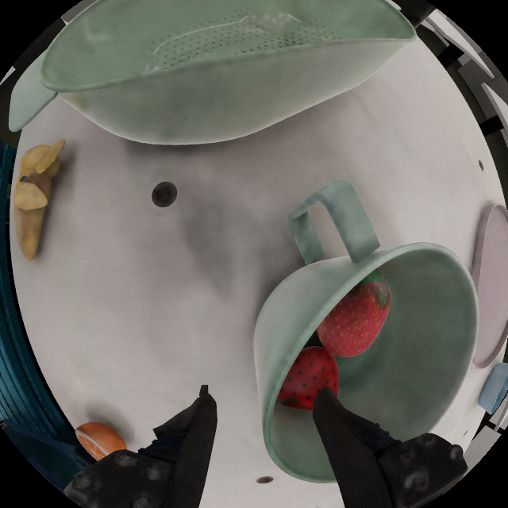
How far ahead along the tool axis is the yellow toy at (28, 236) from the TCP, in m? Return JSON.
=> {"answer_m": 0.024}
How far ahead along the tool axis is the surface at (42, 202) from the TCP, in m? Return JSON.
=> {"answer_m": 0.014}
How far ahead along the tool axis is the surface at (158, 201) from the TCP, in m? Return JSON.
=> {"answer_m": 0.054}
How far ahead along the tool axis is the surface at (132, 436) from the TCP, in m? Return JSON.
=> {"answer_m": 0.054}
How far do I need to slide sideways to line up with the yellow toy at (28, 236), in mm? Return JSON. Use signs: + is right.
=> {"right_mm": -192}
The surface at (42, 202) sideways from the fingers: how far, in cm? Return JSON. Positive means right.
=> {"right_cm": -15.7}
